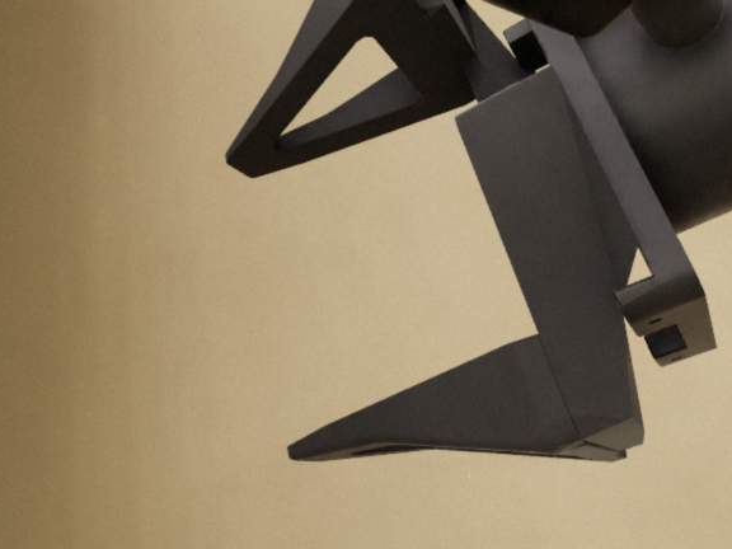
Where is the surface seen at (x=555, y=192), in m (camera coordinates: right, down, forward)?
(0.036, -0.016, 0.131)

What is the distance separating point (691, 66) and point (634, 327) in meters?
0.050

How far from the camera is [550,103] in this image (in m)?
0.134

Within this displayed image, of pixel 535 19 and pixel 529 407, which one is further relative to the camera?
pixel 529 407

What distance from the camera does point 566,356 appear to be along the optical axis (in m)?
0.121

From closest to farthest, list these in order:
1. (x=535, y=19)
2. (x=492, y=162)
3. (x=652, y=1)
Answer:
1. (x=535, y=19)
2. (x=652, y=1)
3. (x=492, y=162)

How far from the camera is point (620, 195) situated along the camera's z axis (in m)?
0.124

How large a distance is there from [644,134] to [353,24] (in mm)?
79

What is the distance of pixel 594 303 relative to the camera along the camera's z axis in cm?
12.3

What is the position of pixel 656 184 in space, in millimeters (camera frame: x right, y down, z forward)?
(58, -18, 139)

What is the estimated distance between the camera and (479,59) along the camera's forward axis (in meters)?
0.200

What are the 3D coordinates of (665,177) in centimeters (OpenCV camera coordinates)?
(5.9, -1.9, 13.8)

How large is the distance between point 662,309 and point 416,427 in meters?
0.052

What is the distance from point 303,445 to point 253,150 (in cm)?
9.1

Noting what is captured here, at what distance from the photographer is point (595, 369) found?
0.119 m

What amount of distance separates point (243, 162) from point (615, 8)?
0.139 meters

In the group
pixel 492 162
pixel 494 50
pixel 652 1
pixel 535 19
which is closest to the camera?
pixel 535 19

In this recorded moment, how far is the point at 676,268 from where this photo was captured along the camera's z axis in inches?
4.60

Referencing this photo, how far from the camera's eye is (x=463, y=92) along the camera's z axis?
0.703 feet

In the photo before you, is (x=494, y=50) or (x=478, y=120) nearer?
(x=478, y=120)

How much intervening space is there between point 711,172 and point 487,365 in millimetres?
59

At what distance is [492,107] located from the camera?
139 millimetres
